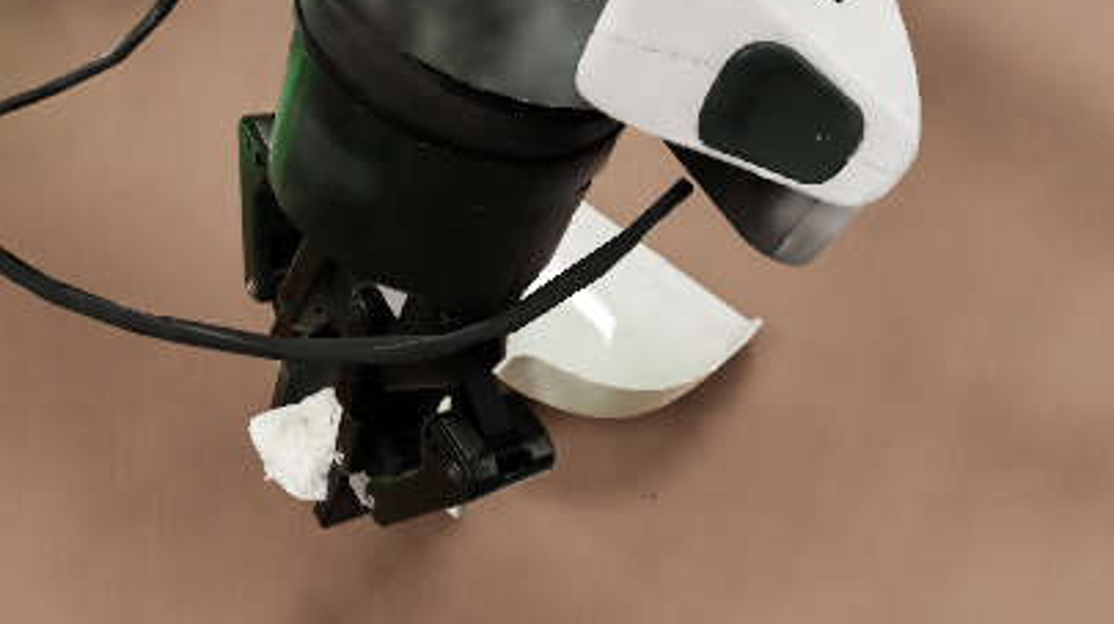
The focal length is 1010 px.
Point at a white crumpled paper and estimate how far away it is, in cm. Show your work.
Location: (295, 432)
Opposite edges: (291, 407), (320, 500)
Apparent span = √((320 - 291)² + (500 - 407)²) = 97 px
Actual span ≈ 3.1 cm
Distance from the camera = focal length × actual span / apparent span = 1010 × 3.1 / 97 = 32.3 cm
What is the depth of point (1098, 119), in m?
0.878
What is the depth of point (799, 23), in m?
0.174
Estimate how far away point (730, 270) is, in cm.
72.0
